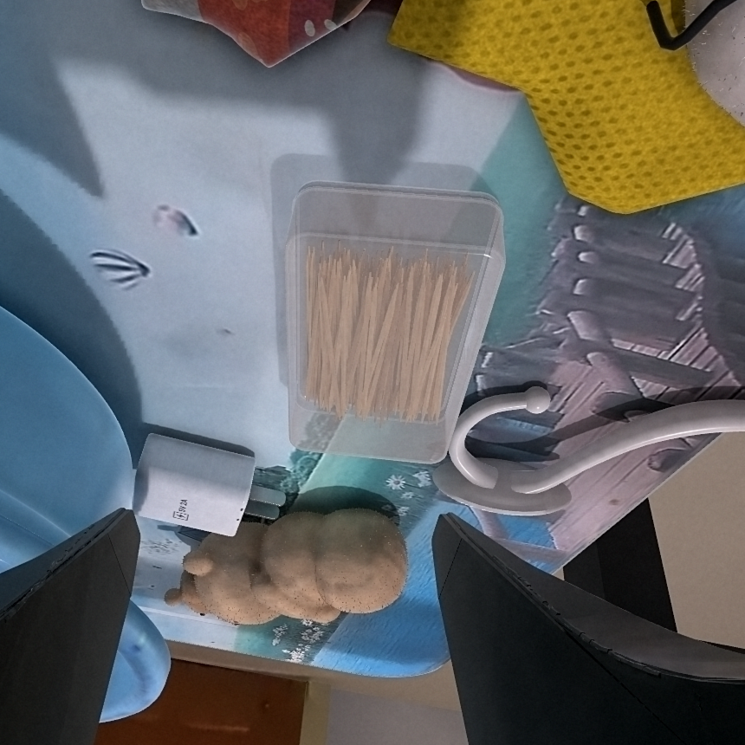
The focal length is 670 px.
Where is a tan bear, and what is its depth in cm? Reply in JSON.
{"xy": [255, 572], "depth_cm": 30.6}
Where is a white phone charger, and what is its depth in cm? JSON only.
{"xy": [217, 495], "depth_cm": 27.1}
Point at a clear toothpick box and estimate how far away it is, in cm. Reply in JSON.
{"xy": [380, 249], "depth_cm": 16.2}
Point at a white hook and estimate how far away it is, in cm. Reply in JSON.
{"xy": [534, 487], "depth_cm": 24.8}
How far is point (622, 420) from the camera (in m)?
0.238
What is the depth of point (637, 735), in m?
0.068
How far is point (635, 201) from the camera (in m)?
0.154
